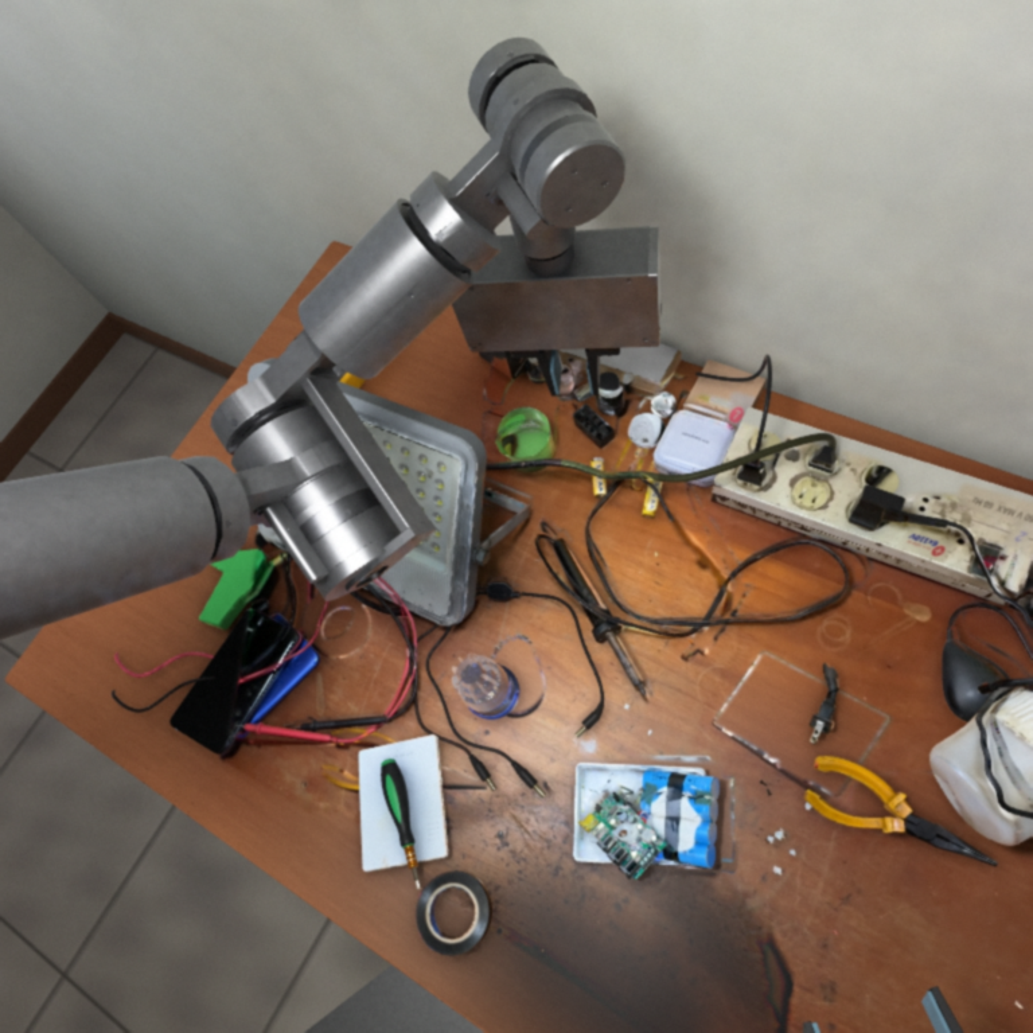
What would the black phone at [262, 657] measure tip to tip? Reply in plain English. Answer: The maximum extent of the black phone at [262, 657] is roughly 5.7 inches.
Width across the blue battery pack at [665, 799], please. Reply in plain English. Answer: Measured across, the blue battery pack at [665, 799] comes to 2.7 inches.
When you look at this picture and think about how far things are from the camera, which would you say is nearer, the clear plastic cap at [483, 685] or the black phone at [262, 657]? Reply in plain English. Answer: Looking at the clear plastic cap at [483, 685] and the black phone at [262, 657], the camera sits closer to the clear plastic cap.
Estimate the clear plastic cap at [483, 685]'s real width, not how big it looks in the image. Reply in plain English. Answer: The estimated width of the clear plastic cap at [483, 685] is 1.8 inches.
